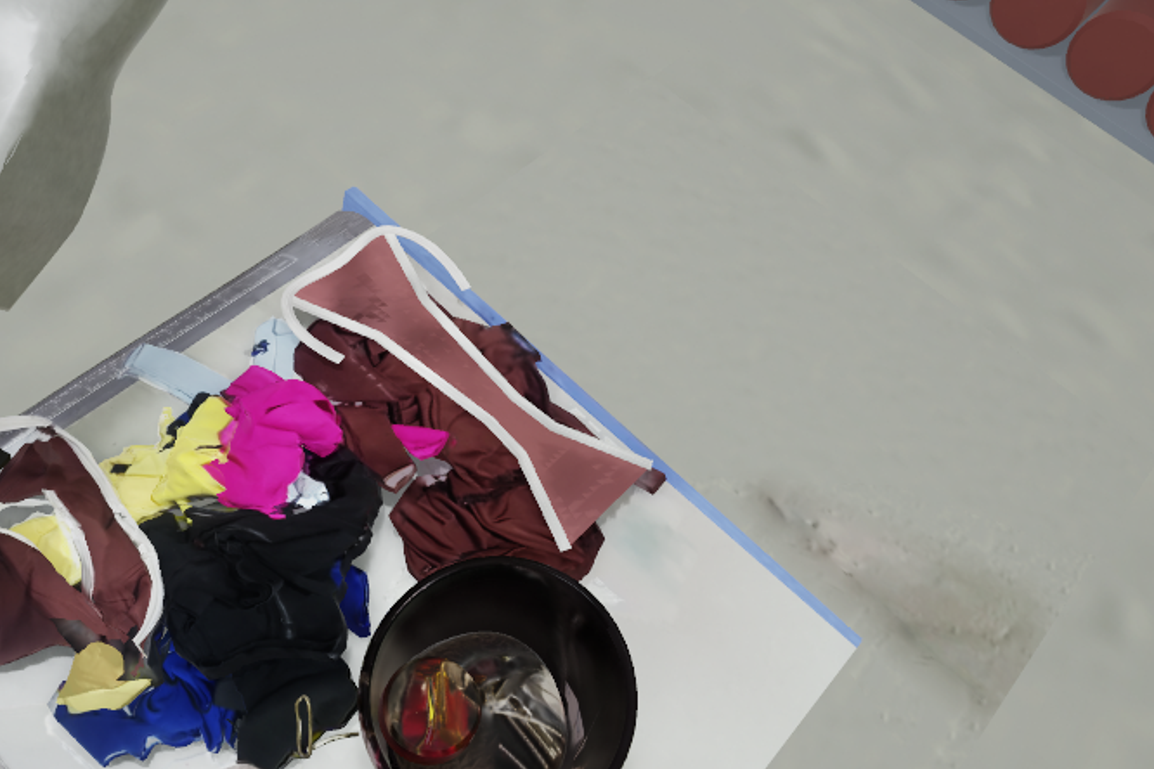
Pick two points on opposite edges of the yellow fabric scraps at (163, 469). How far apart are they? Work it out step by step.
Actual size ≈ 9.8 cm
Opposite edges: (119, 497), (237, 423)
Size in pixels = √((237 − 119)² + (497 − 423)²) = 139 px
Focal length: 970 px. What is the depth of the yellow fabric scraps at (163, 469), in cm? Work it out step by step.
Distance from the camera = focal length × actual size ÷ size in pixels = 970 × 9.8 ÷ 139 = 68.4 cm
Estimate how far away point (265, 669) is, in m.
0.605
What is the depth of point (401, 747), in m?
0.547
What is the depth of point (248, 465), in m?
0.658
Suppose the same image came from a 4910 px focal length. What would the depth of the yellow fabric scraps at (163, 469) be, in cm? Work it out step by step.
Distance from the camera = focal length × actual size ÷ size in pixels = 4910 × 9.8 ÷ 139 = 346.2 cm
